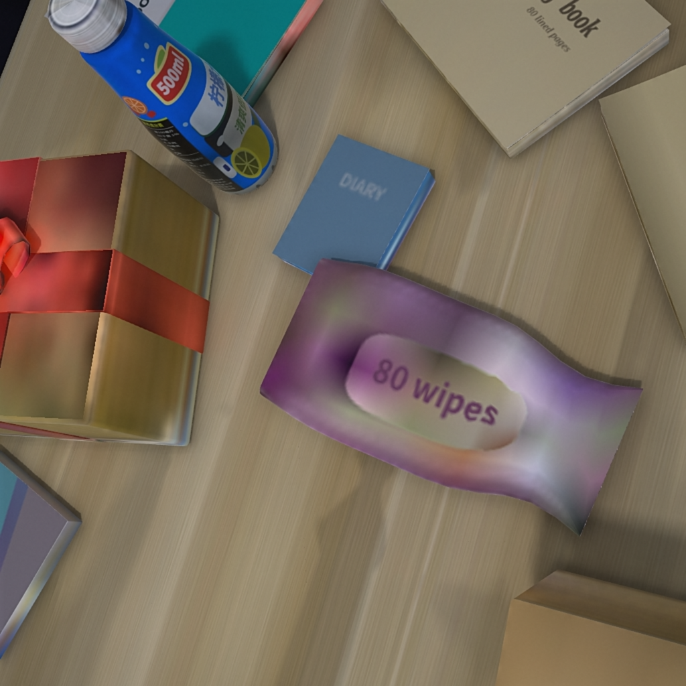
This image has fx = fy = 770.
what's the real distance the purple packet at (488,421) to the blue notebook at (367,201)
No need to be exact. approx. 20cm
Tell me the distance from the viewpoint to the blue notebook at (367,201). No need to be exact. approx. 57cm
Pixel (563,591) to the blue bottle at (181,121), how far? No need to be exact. approx. 38cm
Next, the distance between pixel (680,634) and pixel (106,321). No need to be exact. approx. 37cm
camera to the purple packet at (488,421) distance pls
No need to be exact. approx. 46cm
